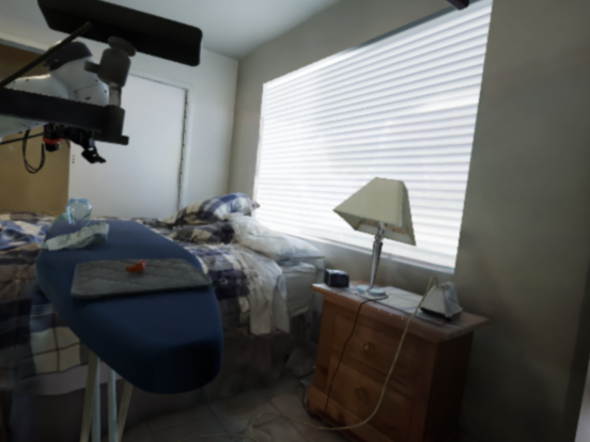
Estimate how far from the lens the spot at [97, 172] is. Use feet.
Approximately 8.6 feet.
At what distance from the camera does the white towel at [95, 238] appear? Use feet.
Approximately 2.5 feet.
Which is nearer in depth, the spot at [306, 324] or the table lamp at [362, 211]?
The table lamp at [362, 211].
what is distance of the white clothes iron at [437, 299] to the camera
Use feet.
Approximately 4.3 feet.
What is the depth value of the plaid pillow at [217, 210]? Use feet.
Approximately 8.5 feet.
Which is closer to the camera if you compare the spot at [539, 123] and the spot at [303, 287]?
The spot at [539, 123].
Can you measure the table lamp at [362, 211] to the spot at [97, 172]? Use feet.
Approximately 7.7 feet.
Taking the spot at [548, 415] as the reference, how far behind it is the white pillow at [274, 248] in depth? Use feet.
Approximately 1.7 feet.
